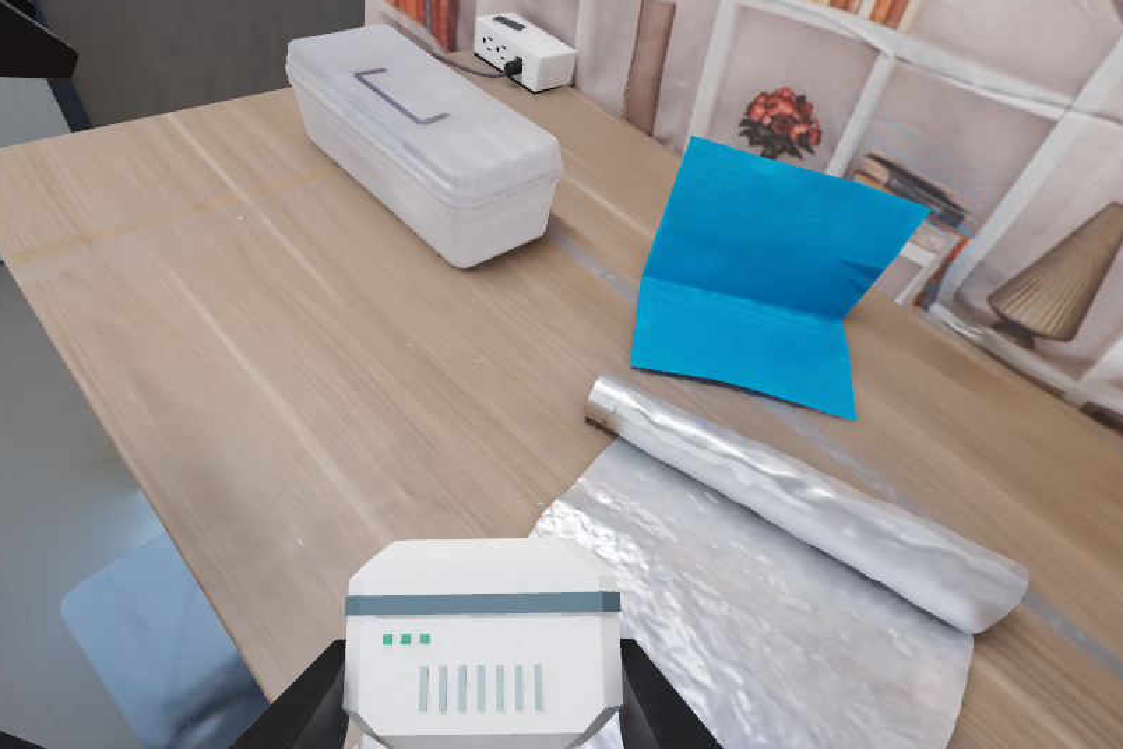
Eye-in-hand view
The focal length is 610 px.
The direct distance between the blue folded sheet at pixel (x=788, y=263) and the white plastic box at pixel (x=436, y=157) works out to 35.3 centimetres.
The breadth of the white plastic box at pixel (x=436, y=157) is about 15.0 centimetres.
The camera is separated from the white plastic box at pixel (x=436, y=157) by 53.6 centimetres.
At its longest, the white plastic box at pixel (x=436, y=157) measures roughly 31.9 centimetres.
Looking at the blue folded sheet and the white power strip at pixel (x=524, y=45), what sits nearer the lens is the blue folded sheet.
